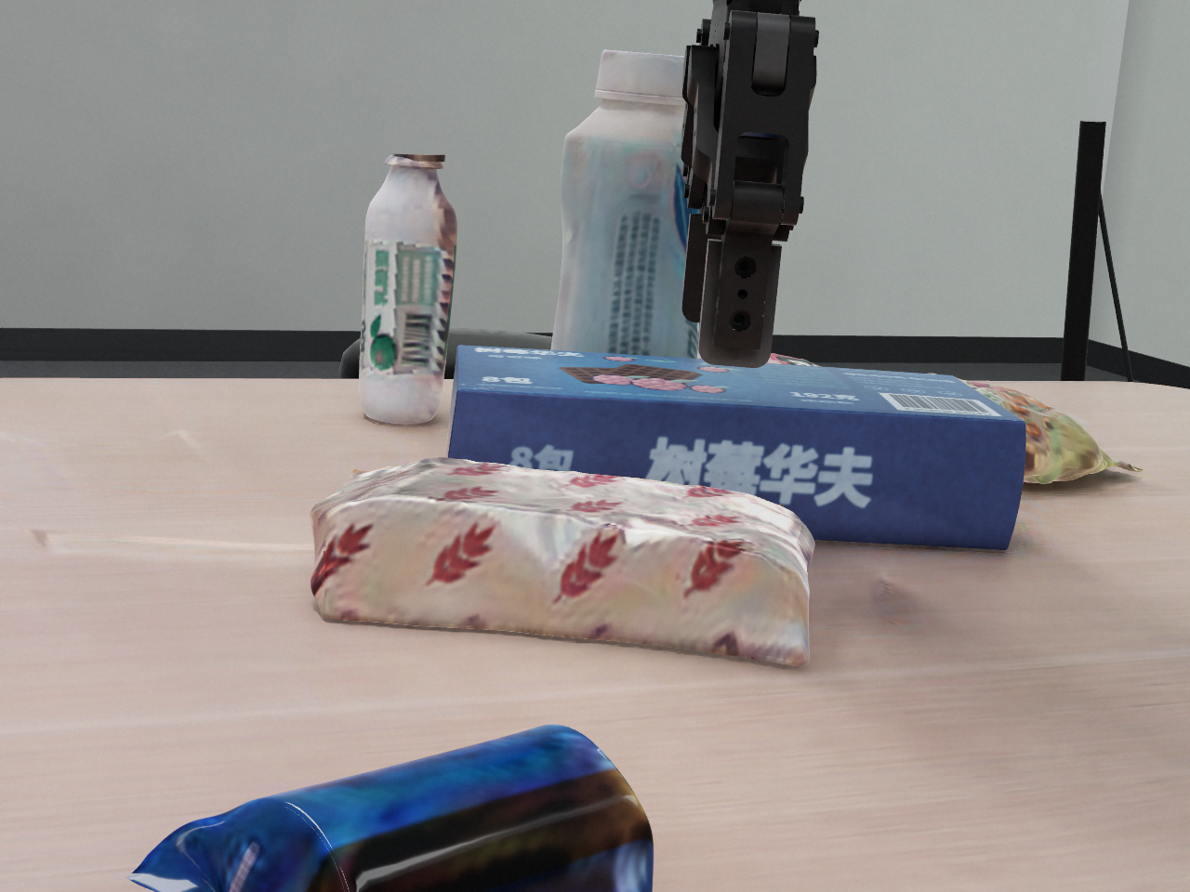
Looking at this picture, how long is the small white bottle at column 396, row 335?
120mm
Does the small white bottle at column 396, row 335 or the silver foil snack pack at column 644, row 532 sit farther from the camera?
the small white bottle
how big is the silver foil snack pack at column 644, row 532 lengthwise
151mm
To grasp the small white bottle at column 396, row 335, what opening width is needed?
41mm
